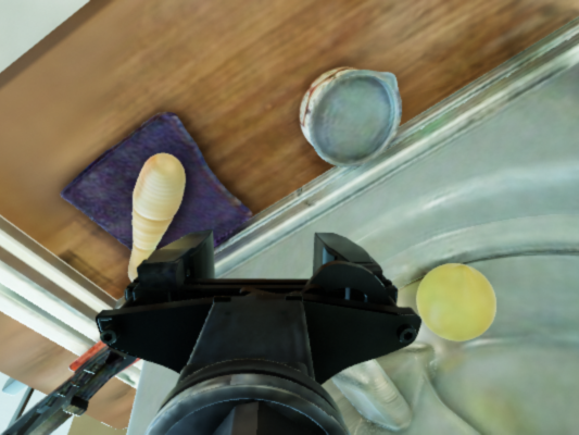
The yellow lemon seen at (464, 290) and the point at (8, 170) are thirty-one centimetres apart.
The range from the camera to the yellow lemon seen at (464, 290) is seventeen centimetres.
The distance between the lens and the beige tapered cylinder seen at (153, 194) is twenty centimetres.
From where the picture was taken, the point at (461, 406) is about twenty-three centimetres away.
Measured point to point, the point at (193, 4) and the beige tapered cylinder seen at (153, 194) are twelve centimetres apart.
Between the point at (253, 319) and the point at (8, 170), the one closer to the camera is the point at (253, 319).
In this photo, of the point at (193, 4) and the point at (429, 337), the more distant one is the point at (429, 337).
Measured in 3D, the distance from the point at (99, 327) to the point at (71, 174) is eighteen centimetres.
